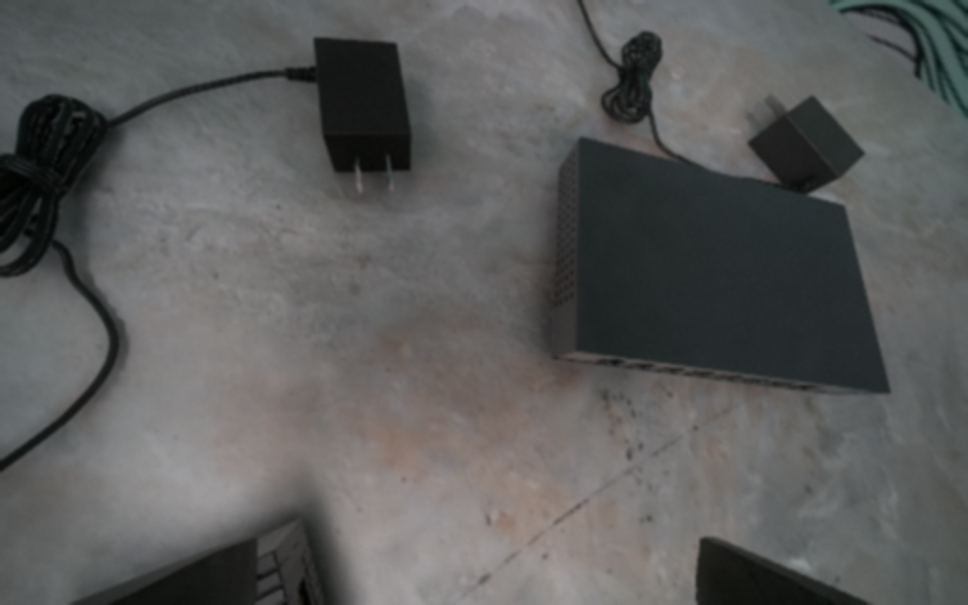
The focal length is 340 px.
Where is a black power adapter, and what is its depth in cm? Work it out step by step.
Location: (806, 142)
Edge pixels: (762, 100), (835, 181)
Apparent span = sqrt((835 - 762)**2 + (181 - 100)**2) = 109 px
Physical span ~ 6.5 cm
Depth = focal length * physical span / apparent span = 340 * 6.5 / 109 = 20.3 cm
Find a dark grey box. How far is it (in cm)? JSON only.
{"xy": [641, 225], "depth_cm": 14.8}
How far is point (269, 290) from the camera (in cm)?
13.4
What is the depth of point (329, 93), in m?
0.134
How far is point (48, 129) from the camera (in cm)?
12.6
